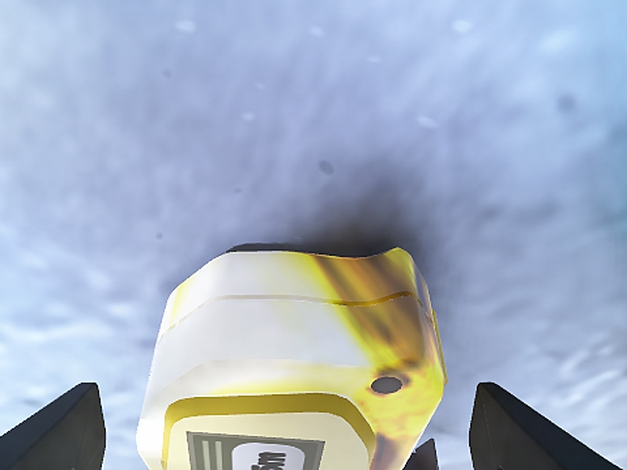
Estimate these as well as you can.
point x=210, y=300 depth (metres) = 0.10
point x=195, y=402 depth (metres) = 0.10
point x=39, y=441 depth (metres) = 0.09
point x=265, y=388 depth (metres) = 0.09
